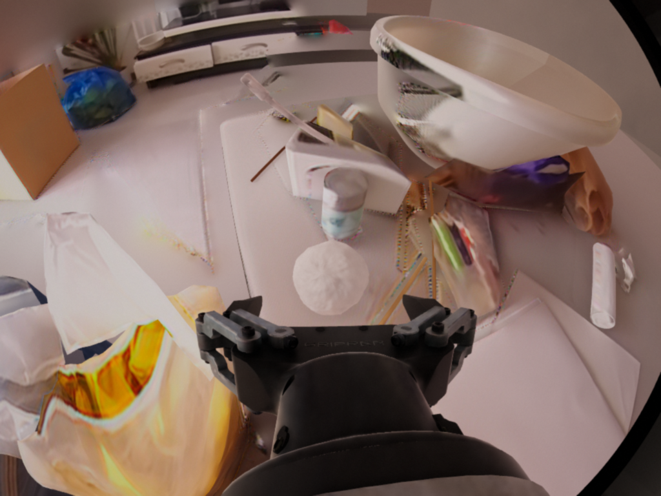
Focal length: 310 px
Can you measure the purple bag at x=490, y=187 to the white desk organiser at x=309, y=150? 237 mm
What's the z-distance of the white desk organiser at x=309, y=150 from the camera? 334 mm
I'm checking: the small white ball at x=316, y=270 further than 190 mm from the camera? Reply YES or NO. YES
Range to the white paper roll at x=603, y=277? 299 mm
